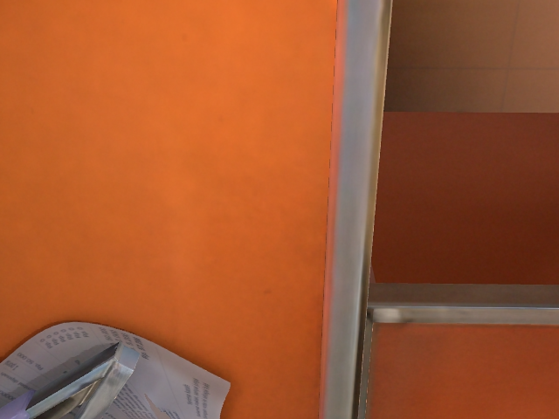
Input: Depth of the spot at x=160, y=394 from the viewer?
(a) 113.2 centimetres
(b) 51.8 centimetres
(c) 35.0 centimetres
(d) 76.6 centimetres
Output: c
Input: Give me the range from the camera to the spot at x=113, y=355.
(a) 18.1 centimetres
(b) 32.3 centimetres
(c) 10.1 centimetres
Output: b
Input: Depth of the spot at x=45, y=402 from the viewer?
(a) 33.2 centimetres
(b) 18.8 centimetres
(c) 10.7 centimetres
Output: a
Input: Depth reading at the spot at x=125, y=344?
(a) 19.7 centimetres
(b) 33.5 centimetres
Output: b
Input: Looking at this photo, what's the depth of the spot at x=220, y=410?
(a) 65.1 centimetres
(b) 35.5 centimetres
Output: b
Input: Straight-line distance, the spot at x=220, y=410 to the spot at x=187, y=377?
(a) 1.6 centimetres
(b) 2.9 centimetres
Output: b
